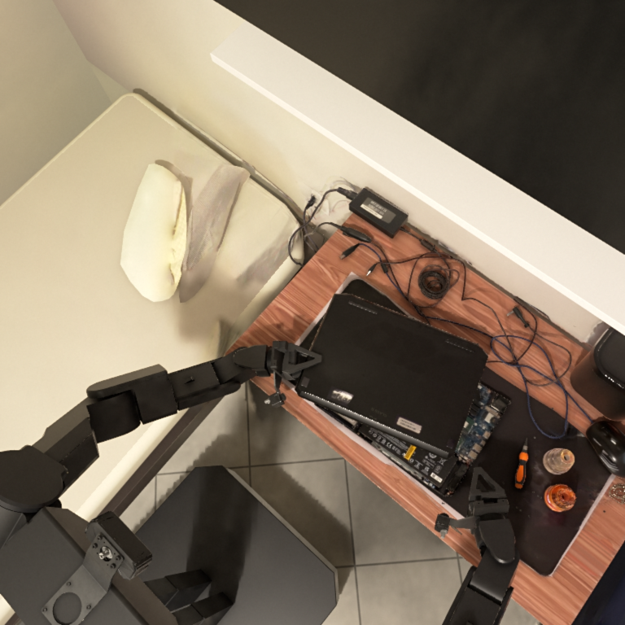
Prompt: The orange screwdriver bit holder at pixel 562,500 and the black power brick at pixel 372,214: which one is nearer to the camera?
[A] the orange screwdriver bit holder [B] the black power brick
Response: [A] the orange screwdriver bit holder

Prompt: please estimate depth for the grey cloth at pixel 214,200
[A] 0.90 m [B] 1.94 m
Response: [B] 1.94 m

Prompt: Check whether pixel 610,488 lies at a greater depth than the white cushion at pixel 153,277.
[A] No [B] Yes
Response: [A] No

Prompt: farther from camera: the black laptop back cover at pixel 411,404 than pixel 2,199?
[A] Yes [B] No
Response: [B] No

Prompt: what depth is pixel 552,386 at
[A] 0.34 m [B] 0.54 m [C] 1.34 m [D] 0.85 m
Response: [C] 1.34 m

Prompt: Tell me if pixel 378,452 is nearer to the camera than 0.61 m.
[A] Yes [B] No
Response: [B] No

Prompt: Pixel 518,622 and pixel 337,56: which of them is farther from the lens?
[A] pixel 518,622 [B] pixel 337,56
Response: [A] pixel 518,622

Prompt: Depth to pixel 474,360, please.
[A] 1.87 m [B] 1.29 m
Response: [B] 1.29 m

